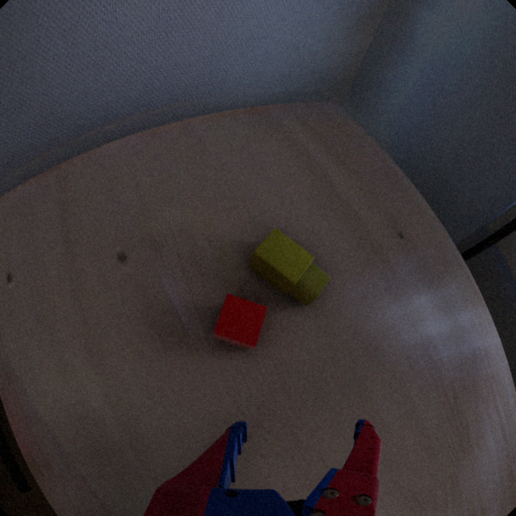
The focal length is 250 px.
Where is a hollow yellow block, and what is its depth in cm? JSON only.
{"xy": [278, 248], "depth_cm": 19.4}
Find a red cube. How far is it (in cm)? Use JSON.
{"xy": [239, 321], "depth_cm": 16.7}
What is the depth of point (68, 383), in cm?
14.5
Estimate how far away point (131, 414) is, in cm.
14.9
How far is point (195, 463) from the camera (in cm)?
7.3
